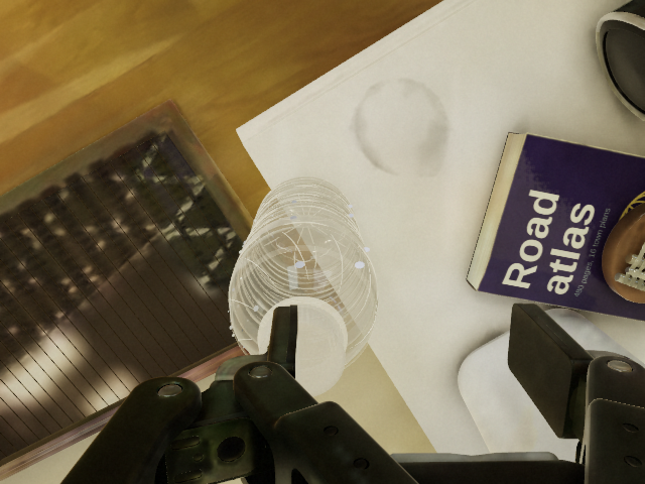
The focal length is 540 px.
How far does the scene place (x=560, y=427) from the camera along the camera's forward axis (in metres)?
0.131

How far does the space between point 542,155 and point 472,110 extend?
53mm

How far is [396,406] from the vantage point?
0.702m

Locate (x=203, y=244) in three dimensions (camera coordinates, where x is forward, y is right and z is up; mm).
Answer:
(1056, -235, -5)

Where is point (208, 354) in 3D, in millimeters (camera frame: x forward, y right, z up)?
(1127, -240, -236)

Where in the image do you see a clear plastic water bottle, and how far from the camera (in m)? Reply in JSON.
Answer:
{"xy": [304, 261], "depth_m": 0.197}

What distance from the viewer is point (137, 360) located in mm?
1126

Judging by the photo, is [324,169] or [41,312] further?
[41,312]

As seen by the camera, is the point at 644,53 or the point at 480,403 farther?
the point at 480,403

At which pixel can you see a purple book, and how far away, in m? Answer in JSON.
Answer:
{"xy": [557, 206], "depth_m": 0.334}

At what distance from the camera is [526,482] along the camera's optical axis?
8.7cm

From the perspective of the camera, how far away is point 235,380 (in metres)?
0.113

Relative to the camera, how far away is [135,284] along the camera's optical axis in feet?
3.536

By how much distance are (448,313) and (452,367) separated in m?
0.044

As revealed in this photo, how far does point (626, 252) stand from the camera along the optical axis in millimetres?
325

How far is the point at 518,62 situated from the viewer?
33.6cm

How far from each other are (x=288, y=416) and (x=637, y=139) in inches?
13.70

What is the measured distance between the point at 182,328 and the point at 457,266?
843mm

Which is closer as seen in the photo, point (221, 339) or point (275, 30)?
point (275, 30)
